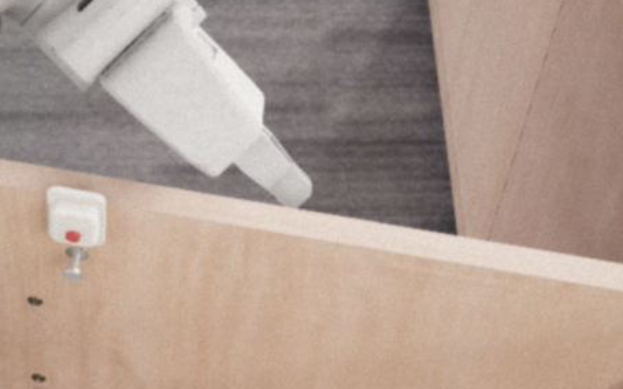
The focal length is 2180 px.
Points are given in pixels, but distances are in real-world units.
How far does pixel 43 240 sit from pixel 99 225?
0.142 feet

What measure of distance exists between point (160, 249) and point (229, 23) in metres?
1.109

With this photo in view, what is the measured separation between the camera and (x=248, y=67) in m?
2.198

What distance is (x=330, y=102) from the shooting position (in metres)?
2.186

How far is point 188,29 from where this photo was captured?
1049mm

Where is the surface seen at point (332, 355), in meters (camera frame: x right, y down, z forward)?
(0.011, 0.089, 1.207)

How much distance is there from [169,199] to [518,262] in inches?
7.09

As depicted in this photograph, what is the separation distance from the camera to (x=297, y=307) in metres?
1.165

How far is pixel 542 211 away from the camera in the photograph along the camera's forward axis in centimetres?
170.3

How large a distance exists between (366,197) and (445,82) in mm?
136

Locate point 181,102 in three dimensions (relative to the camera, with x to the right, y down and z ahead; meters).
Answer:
(-0.062, -0.044, 1.043)

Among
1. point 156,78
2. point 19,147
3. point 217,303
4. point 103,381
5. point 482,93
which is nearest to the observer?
point 156,78

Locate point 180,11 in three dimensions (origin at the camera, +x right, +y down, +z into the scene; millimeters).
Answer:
(-64, -89, 1064)

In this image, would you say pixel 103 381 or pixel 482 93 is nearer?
pixel 103 381

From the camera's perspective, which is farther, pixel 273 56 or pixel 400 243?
pixel 273 56

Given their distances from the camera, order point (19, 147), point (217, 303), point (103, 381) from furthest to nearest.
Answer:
point (19, 147) → point (103, 381) → point (217, 303)

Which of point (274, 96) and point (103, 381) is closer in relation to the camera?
point (103, 381)

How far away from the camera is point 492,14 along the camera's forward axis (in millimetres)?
1889

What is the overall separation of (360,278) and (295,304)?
0.051m

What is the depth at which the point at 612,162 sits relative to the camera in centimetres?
148.4

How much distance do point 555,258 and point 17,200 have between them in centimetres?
27.6

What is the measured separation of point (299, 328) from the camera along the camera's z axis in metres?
1.185

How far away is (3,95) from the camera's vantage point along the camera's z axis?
215.6 centimetres
